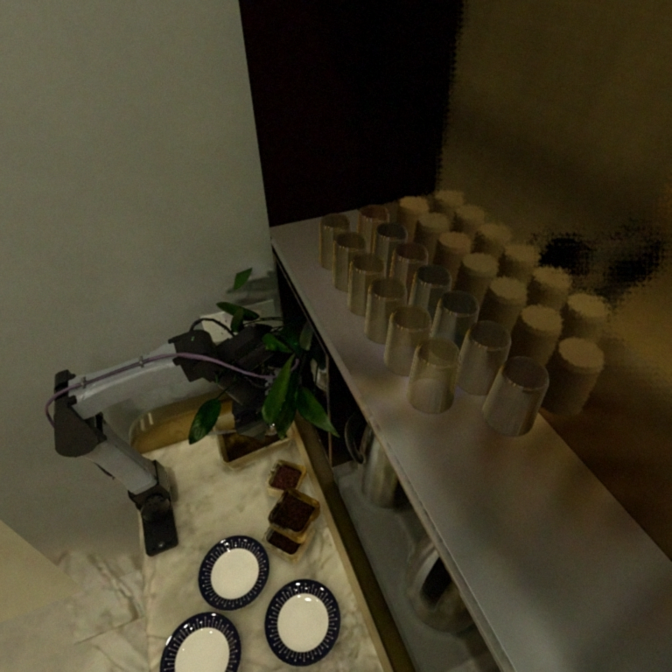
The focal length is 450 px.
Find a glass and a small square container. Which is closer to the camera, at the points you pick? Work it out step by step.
Glass: at (443, 376), depth ≈ 55.5 cm
Small square container: at (283, 549), depth ≈ 97.4 cm
Comparison: 55.5 < 97.4
Closer to the camera: glass
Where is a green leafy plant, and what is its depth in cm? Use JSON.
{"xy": [281, 401], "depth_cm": 72.8}
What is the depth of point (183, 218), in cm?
88.6
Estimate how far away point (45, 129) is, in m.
0.711
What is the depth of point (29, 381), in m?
0.994
